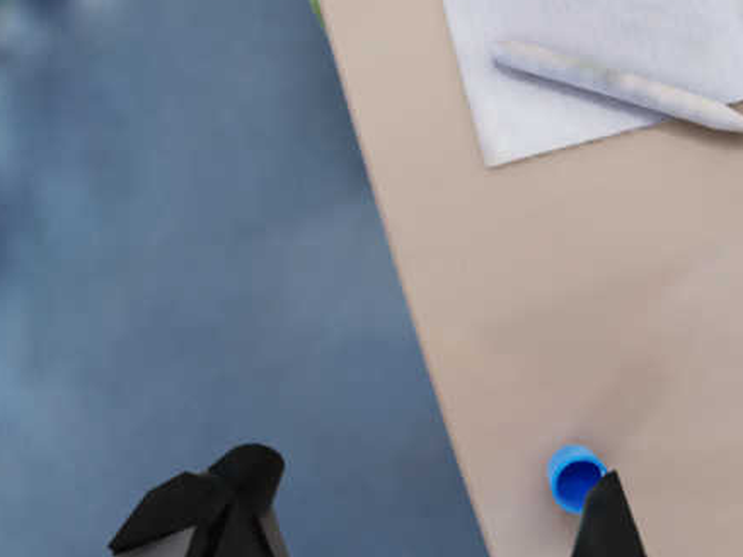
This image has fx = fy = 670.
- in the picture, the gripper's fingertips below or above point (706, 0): below
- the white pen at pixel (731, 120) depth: 29.9cm
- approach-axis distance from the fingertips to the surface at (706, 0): 26.2cm
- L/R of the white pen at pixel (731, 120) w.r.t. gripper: right
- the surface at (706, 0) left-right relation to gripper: right
